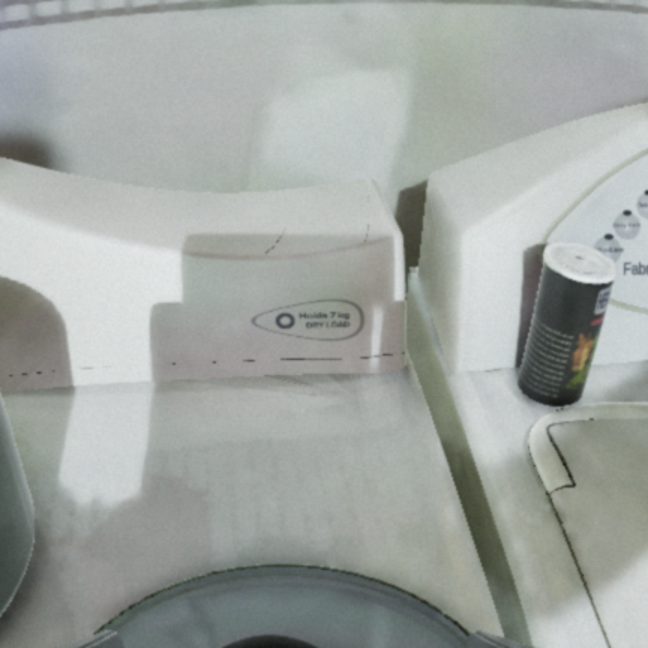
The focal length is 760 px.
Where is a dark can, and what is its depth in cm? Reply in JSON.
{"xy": [582, 288], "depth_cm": 37.8}
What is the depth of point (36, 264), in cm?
44.5
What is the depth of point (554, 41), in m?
0.724
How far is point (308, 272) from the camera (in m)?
0.453
